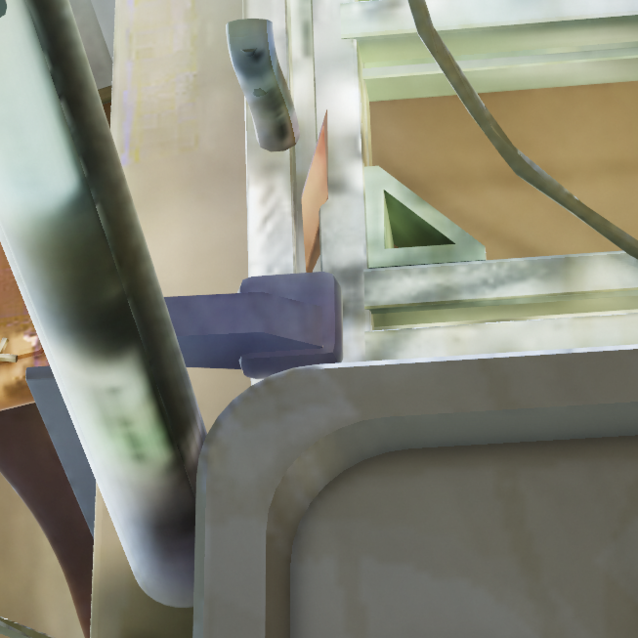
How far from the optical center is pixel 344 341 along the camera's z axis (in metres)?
0.88

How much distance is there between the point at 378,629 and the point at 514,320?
0.721 feet

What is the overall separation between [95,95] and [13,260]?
6.2cm

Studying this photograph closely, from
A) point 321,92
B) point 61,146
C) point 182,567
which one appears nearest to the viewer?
point 61,146

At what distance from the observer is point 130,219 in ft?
2.36

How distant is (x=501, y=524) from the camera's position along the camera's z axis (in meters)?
0.70

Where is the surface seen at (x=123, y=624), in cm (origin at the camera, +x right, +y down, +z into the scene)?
(-6.0, 9.4, 88.5)

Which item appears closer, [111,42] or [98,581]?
[98,581]

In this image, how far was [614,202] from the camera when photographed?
0.94 m

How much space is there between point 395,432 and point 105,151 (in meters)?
0.10

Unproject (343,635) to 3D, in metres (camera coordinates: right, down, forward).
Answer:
(0.006, 0.076, 0.691)

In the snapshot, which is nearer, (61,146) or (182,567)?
(61,146)

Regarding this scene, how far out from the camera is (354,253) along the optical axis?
2.950 ft

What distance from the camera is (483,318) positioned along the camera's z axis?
89.4 centimetres

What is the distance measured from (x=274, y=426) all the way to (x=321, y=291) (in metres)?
0.16

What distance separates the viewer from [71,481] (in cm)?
94.8

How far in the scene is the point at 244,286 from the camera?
0.88 m

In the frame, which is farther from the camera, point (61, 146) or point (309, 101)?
point (309, 101)

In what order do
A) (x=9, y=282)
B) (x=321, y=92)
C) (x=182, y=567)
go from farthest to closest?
(x=9, y=282) > (x=321, y=92) > (x=182, y=567)

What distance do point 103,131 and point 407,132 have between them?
0.29 m

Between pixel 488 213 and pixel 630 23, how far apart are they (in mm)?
77

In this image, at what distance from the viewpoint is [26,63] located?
642 millimetres

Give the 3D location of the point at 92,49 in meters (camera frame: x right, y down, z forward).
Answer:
(-0.154, -0.183, 1.954)
